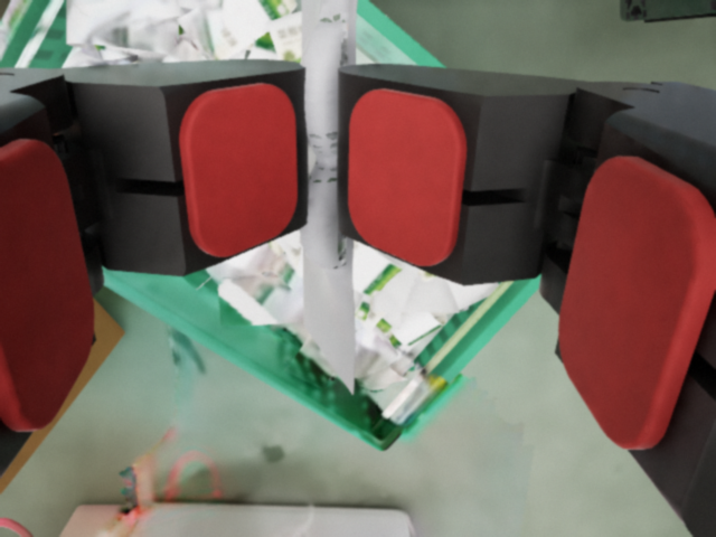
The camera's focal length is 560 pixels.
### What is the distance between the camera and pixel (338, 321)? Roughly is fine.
approximately 18cm

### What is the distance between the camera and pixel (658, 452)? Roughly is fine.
approximately 7cm

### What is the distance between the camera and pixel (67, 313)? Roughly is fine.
approximately 8cm

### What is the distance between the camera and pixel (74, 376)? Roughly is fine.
approximately 8cm

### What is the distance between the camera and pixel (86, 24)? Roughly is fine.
approximately 52cm

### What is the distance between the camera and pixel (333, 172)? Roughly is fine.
approximately 14cm

